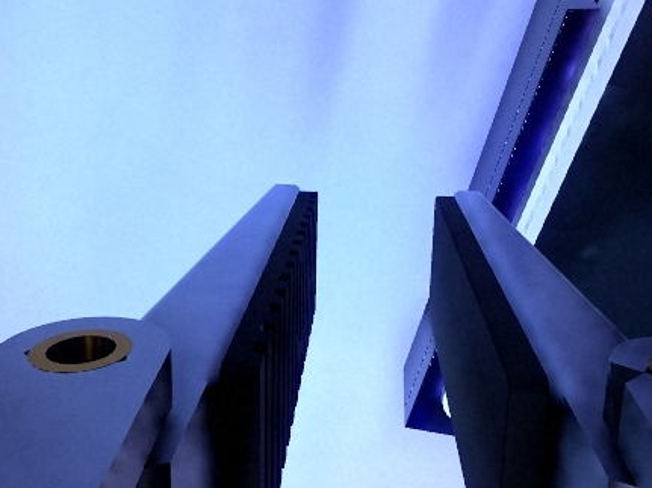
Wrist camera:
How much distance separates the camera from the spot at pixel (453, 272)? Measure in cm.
I'd estimate 8.8 cm.
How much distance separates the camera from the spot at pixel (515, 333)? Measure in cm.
I'd estimate 6.1 cm.
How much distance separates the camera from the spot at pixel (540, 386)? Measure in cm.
I'd estimate 5.3 cm.
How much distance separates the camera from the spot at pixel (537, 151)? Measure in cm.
I'd estimate 15.1 cm.
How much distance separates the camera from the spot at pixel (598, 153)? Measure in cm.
I'd estimate 15.8 cm.
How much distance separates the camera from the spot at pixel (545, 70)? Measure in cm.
I'd estimate 14.0 cm.
